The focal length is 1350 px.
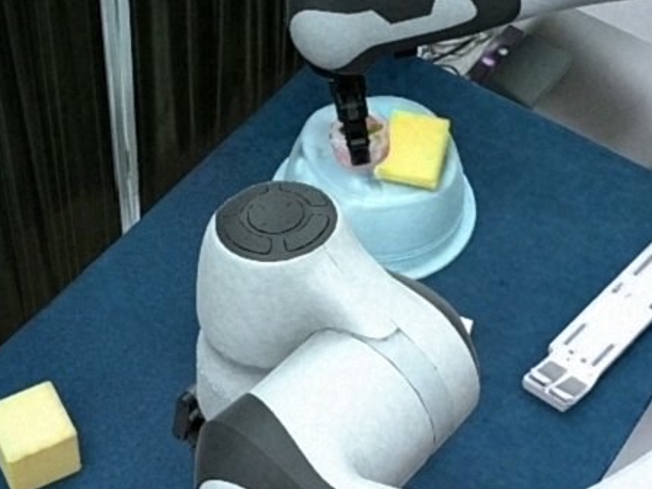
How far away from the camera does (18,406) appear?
1334mm

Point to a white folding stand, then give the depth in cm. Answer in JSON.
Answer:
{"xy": [643, 284], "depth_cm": 155.7}

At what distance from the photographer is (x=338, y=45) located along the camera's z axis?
3.994 feet

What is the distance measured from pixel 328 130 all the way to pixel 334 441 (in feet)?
2.954

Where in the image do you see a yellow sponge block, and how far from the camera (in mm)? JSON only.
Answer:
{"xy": [421, 150], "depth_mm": 1540}

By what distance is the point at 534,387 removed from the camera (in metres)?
1.459

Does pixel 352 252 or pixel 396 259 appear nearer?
pixel 352 252

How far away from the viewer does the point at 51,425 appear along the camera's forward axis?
1.323 m

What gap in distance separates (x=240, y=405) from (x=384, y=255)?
831 millimetres

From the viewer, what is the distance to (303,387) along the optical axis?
2.360 feet

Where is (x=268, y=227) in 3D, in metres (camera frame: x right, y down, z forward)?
(-0.032, -0.009, 0.747)

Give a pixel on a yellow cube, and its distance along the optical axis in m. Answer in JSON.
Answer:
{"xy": [24, 431], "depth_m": 1.317}

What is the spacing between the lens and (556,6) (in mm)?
1111

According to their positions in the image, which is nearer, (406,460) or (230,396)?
(406,460)

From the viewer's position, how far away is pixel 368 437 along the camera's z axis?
2.335 ft

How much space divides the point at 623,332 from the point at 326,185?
370mm

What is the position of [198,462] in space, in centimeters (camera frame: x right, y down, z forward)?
(-6.8, 11.5, 72.1)

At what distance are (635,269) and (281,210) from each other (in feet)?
2.951

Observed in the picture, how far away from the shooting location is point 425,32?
1162 millimetres
